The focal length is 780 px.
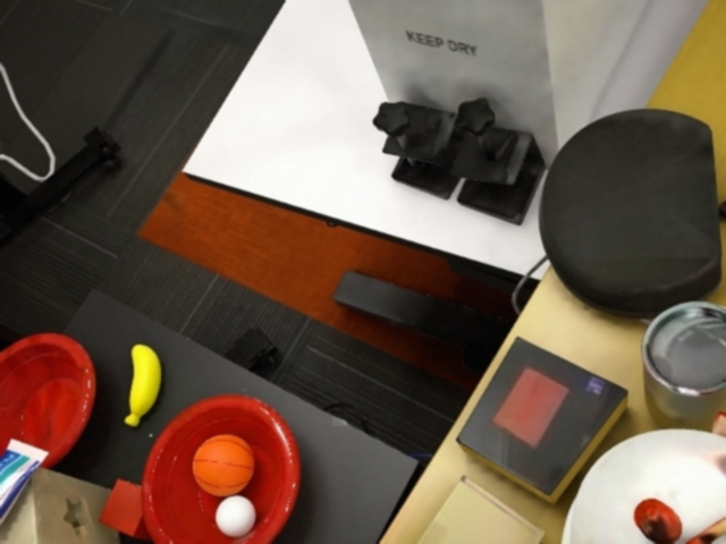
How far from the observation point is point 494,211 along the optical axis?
966mm

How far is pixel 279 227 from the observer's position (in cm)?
188.9

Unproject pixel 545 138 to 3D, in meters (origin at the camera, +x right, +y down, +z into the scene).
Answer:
(0.215, -0.158, 0.923)

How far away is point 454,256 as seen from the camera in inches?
38.72

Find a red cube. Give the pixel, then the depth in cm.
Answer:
(128,519), 80.6 cm

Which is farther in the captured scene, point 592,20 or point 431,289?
point 431,289

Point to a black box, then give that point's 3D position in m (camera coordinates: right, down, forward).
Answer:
(529, 400), at (0.150, 0.116, 0.703)

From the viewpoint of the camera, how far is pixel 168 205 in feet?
6.66

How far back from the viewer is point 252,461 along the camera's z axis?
32.03 inches

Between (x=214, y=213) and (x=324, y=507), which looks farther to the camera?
(x=214, y=213)

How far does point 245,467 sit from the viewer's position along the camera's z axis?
80.1 centimetres

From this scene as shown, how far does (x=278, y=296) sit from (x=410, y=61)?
3.172 ft

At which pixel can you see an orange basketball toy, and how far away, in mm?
(233,457), 794 mm

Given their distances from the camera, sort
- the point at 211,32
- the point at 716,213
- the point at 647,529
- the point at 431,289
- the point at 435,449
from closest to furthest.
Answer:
1. the point at 647,529
2. the point at 716,213
3. the point at 435,449
4. the point at 431,289
5. the point at 211,32

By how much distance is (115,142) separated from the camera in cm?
209.2

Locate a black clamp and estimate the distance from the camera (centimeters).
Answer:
(491, 185), 97.9 centimeters

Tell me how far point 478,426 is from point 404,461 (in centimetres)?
11.7

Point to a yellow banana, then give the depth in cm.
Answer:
(140, 393), 89.2 cm

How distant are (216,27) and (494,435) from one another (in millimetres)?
1864

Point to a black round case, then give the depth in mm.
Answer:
[608, 221], 745 mm

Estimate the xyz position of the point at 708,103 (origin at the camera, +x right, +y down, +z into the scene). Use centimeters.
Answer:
(36.9, -18.0, 83.4)

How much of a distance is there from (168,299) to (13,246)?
0.56 m

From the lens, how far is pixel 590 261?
0.73 metres
